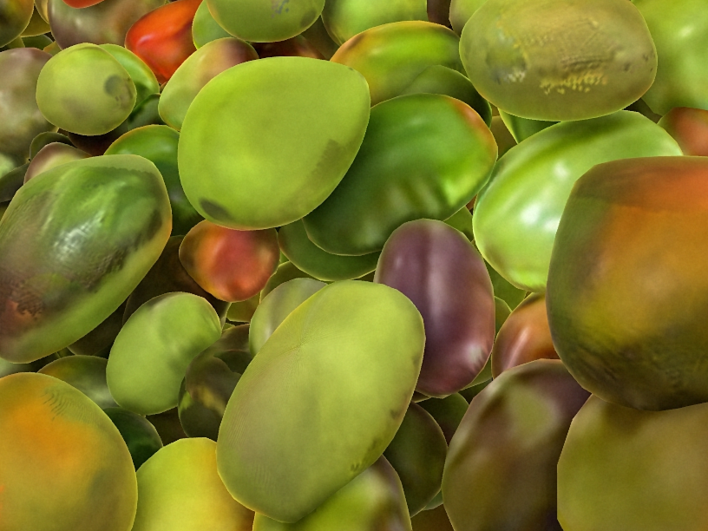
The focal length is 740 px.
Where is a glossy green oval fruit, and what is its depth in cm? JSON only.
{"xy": [61, 259], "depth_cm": 19.6}
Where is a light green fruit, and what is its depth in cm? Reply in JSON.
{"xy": [270, 109], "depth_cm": 18.0}
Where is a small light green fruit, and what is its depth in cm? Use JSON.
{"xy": [96, 86], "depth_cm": 24.8}
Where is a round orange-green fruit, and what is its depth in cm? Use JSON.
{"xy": [71, 494], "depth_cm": 14.5}
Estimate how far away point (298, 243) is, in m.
0.21
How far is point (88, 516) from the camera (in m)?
0.15
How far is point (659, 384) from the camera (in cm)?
12.0
